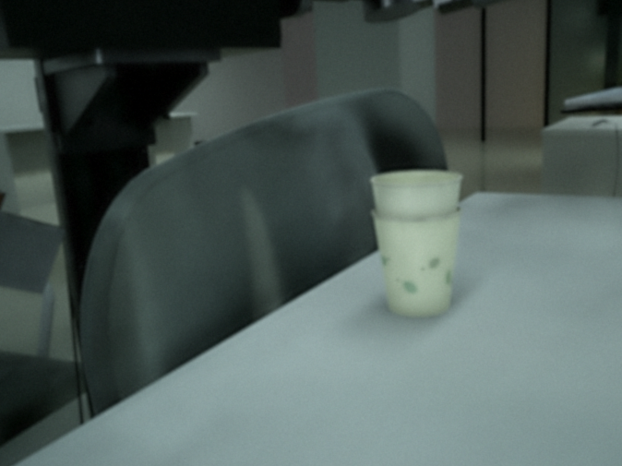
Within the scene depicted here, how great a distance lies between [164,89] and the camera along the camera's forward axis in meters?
0.82

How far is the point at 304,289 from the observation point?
615 mm

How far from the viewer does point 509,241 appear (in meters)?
0.69

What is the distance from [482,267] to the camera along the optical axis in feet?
1.97

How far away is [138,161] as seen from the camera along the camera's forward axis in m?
0.94

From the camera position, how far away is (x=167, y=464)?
0.31 metres

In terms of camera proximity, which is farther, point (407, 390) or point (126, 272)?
point (126, 272)

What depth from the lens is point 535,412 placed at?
334mm

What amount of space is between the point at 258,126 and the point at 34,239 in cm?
46.4

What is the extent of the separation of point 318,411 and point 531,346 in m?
0.17

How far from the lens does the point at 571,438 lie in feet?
1.01

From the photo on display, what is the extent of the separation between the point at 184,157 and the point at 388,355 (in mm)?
229

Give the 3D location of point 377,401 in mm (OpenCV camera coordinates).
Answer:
(40, 102, 358)

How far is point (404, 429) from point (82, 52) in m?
0.56

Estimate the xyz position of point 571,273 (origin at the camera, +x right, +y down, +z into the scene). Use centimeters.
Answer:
(25.0, 3.9, 56.4)

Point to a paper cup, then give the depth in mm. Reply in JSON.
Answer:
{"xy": [417, 250], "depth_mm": 464}

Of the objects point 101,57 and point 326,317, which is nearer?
point 326,317

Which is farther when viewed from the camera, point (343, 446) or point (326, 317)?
point (326, 317)
